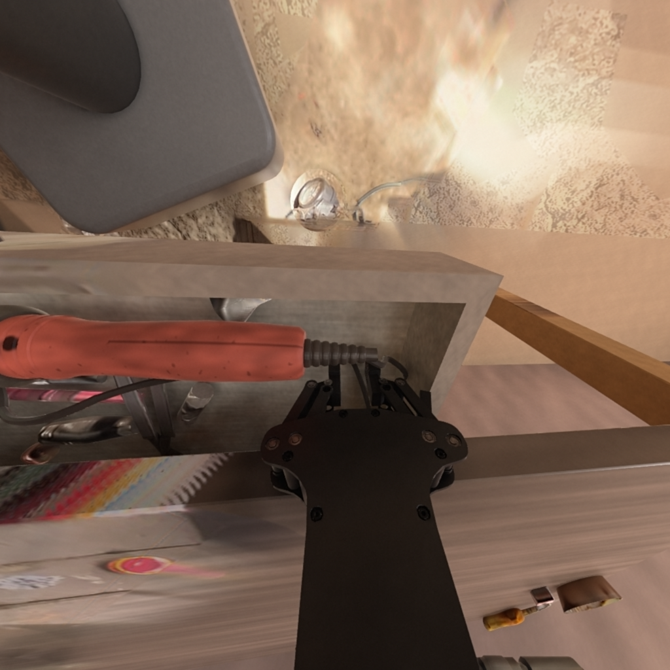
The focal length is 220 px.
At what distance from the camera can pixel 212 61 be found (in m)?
0.369

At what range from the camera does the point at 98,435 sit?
0.573ft

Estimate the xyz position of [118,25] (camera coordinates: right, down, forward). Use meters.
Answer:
(-0.308, -0.440, 0.318)

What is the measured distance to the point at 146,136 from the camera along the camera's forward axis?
0.406 meters

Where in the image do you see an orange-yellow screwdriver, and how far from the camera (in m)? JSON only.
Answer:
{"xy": [508, 615], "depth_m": 0.378}

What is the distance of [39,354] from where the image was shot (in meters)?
0.102

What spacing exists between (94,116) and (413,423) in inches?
26.72

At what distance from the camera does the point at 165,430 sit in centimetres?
18.9

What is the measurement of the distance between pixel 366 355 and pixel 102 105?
59.6 cm

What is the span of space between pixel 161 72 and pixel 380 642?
66.9 centimetres

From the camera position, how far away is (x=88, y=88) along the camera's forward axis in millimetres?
319

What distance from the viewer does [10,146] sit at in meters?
0.395

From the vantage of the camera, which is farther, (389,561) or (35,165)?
(35,165)

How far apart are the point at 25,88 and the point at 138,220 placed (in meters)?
0.210

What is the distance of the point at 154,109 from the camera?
1.280 feet

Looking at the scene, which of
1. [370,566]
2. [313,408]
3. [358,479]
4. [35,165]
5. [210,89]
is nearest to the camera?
[370,566]

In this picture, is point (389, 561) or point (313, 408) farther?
point (313, 408)

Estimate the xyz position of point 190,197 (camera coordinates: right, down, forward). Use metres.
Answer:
(-0.302, -0.287, 0.469)
